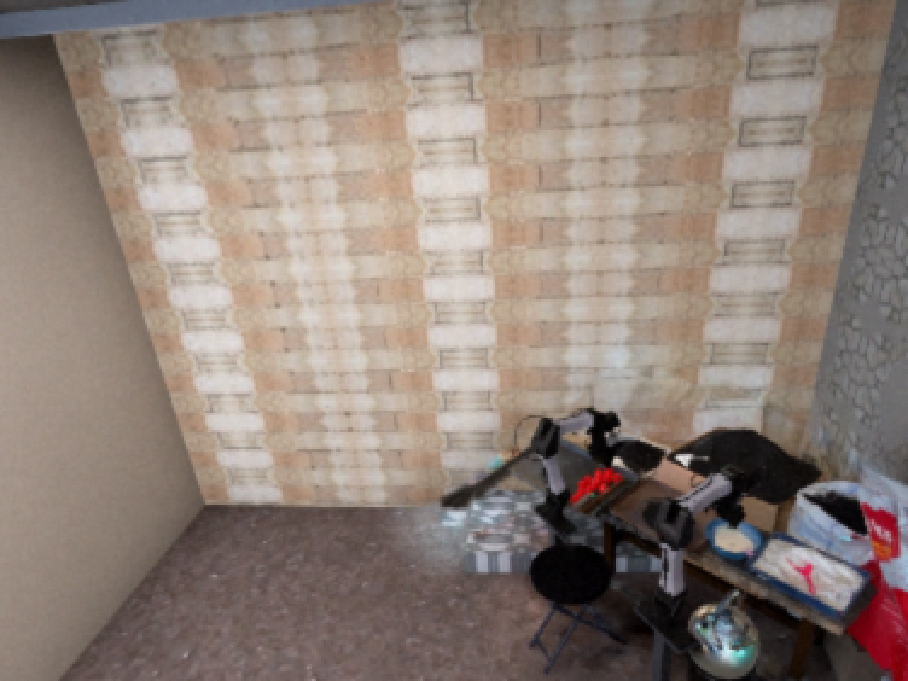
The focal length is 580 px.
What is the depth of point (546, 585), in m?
2.099
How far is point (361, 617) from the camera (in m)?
2.539
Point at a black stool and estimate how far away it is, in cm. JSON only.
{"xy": [551, 571], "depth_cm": 216.0}
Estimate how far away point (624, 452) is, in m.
2.736
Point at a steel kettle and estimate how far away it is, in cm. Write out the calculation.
Position in the image: (732, 641)
Endpoints: (723, 606), (723, 678)
Size in the image = 678 - 606 = 72 px
True size: about 22.8 cm
Distance = focal length * true size / size in the image = 580 * 22.8 / 72 = 183.7 cm
